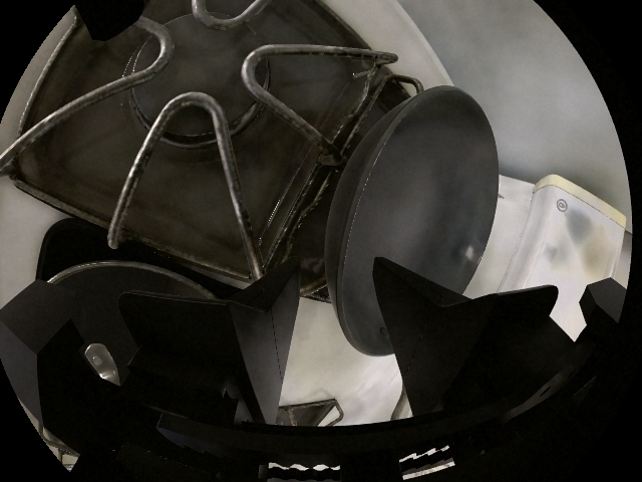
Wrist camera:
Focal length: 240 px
How far are pixel (x=488, y=43) and the stove grate seen at (x=418, y=85) from each other? Answer in mm. Answer: 129mm
How much distance separates the camera from pixel (x=313, y=131)? Answer in mm. Answer: 121mm
Is the stove grate seen at (x=418, y=85) more remote from the camera than pixel (x=74, y=163)? Return a boolean. Answer: true
depth of pixel (x=448, y=334)
Answer in mm. Answer: 51mm
Please tell me the depth of pixel (x=339, y=133) as seen from the camera. Answer in mm. Answer: 169mm
What is the depth value of pixel (x=395, y=373)? Answer in mm. Answer: 350mm
What distance is there between pixel (x=339, y=133) and pixel (x=313, y=131)? Answer in mm. Answer: 56mm
